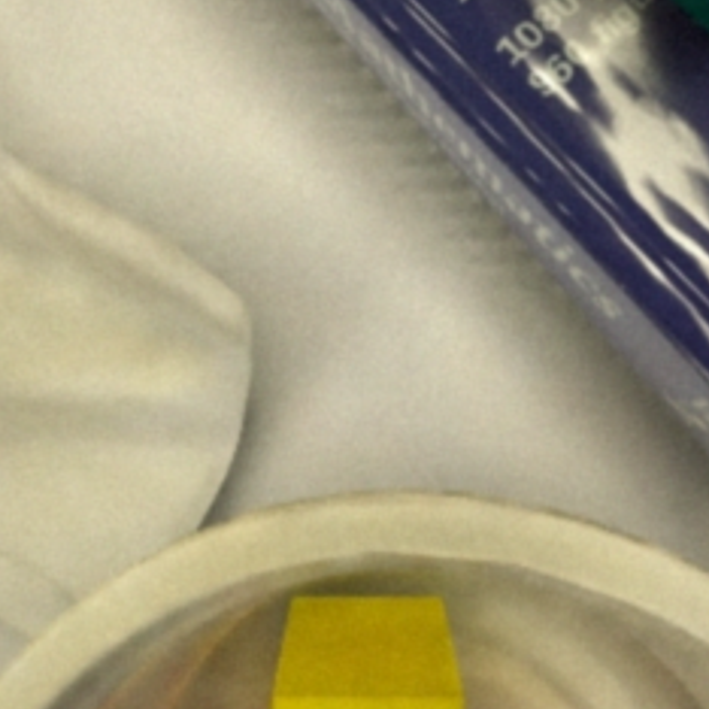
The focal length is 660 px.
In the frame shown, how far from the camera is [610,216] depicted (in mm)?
96

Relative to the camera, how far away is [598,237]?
9.7 centimetres

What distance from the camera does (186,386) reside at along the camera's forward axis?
0.14 m

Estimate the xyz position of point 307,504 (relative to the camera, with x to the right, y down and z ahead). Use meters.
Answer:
(-0.006, 0.018, 0.090)

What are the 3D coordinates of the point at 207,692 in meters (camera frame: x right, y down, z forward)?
(-0.029, 0.064, 0.145)

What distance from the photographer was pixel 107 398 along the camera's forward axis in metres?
0.14

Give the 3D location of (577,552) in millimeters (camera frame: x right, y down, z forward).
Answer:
(27, 23, 85)

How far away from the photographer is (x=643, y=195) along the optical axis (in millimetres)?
95

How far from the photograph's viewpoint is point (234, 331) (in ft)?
0.41

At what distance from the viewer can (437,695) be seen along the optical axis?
0.368ft

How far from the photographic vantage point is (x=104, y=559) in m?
0.15

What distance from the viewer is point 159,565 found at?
0.306 ft
